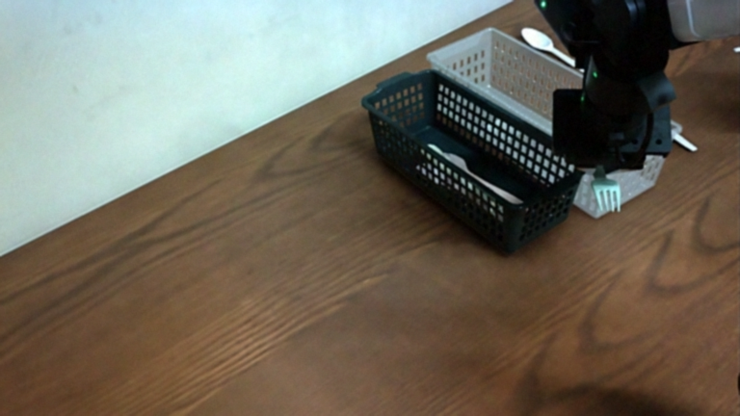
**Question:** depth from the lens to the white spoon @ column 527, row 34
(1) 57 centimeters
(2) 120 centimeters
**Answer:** (2)

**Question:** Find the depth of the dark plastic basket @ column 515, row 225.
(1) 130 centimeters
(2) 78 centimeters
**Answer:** (2)

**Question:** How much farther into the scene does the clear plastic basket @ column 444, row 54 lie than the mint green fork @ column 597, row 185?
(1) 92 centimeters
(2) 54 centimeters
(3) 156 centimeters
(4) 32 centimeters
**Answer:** (4)

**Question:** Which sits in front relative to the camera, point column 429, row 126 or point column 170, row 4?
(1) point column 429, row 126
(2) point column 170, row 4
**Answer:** (2)

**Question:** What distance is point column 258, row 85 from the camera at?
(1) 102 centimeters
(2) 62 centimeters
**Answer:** (1)

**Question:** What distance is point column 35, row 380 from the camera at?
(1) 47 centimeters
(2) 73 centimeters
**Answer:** (2)

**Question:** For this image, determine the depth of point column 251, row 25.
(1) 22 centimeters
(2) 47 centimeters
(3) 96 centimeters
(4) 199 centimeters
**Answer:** (3)

